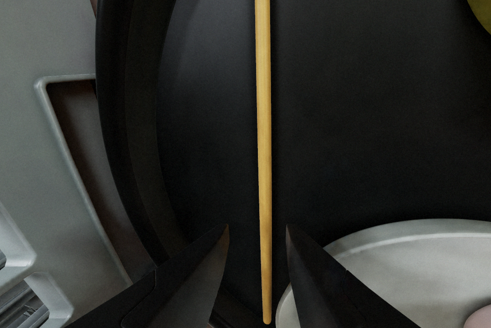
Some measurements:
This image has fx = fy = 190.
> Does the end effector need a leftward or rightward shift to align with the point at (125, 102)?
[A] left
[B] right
A
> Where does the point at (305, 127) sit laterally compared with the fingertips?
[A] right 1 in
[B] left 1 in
A
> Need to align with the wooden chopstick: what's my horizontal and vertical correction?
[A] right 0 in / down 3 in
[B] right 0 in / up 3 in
B
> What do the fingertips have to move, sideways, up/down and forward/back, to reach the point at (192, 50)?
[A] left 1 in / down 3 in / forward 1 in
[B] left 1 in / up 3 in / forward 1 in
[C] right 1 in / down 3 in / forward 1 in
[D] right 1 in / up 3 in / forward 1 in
B
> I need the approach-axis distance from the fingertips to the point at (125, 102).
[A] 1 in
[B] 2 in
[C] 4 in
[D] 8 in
A
